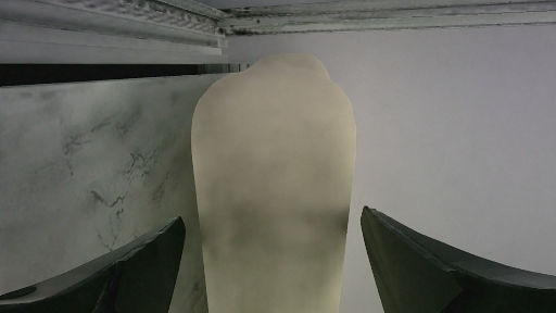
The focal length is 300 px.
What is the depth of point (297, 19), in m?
0.349
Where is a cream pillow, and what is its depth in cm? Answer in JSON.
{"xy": [294, 216], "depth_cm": 12.5}
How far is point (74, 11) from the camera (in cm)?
17.1
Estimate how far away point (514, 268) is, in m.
0.072
